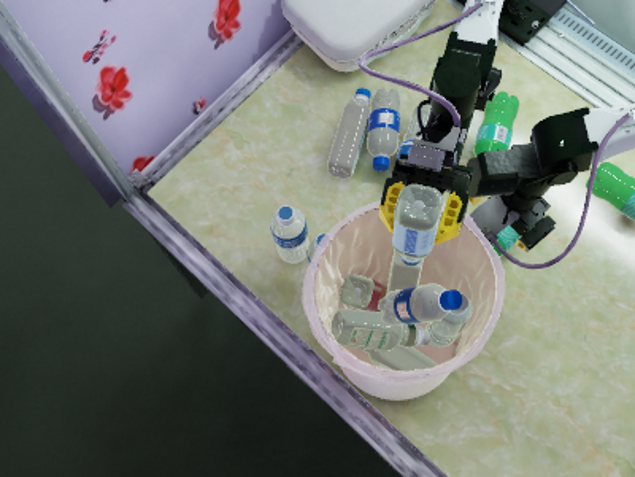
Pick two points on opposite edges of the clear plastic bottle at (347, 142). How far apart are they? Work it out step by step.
Real span ≈ 16.8 cm
Edge pixels: (337, 178), (362, 95)
Apparent span = √((362 − 337)² + (178 − 95)²) = 87 px
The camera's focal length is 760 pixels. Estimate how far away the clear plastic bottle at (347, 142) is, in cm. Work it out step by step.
Distance = focal length × real span / apparent span = 760 × 16.8 / 87 = 146.8 cm
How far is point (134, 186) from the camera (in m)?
1.55
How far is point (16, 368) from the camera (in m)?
2.30
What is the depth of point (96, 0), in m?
1.17
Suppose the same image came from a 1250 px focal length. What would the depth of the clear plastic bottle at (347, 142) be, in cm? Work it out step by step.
Distance = focal length × real span / apparent span = 1250 × 16.8 / 87 = 241.4 cm
